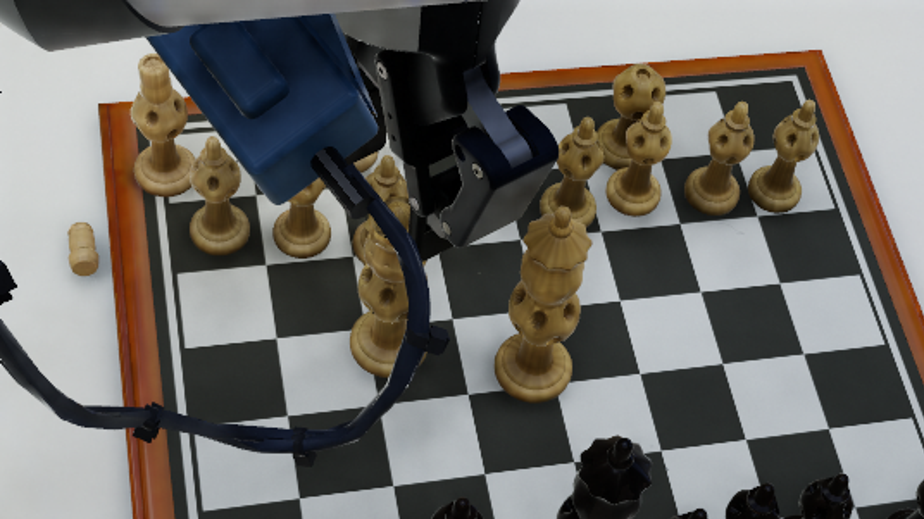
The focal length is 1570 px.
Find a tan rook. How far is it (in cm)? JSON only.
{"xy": [154, 99], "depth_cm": 68.1}
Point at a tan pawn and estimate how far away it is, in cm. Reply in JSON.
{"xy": [731, 142], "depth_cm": 72.6}
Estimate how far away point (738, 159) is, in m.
0.733
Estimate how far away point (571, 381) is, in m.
0.706
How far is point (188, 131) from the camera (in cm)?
75.1
